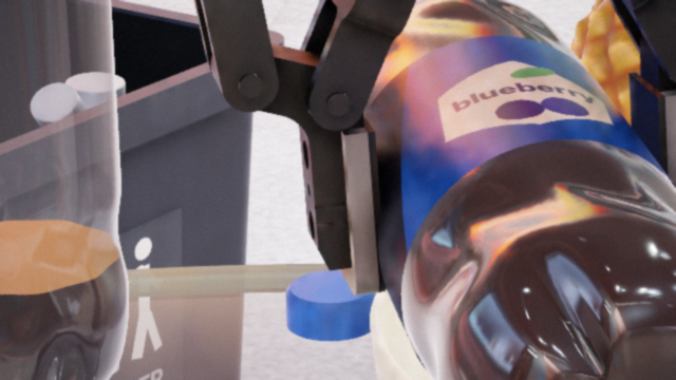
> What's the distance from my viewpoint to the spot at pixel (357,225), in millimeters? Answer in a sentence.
Seen from the camera, the spot at pixel (357,225) lies at a depth of 535 mm.
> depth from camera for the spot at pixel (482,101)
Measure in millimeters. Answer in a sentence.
From the viewpoint of this photo, the spot at pixel (482,101) is 530 mm away.
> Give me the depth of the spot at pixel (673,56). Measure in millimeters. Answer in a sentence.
The spot at pixel (673,56) has a depth from the camera of 536 mm.
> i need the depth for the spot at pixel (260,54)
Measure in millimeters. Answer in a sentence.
The image puts the spot at pixel (260,54) at a depth of 520 mm.
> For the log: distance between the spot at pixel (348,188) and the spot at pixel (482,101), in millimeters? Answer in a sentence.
Between the spot at pixel (348,188) and the spot at pixel (482,101), the distance is 34 mm.
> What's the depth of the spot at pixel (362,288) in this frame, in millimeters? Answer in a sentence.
The spot at pixel (362,288) appears at a camera distance of 540 mm.
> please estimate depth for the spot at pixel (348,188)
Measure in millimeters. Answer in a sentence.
In this image, the depth of the spot at pixel (348,188) is roughly 533 mm.
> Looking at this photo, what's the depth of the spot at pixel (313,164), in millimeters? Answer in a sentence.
The spot at pixel (313,164) appears at a camera distance of 534 mm.
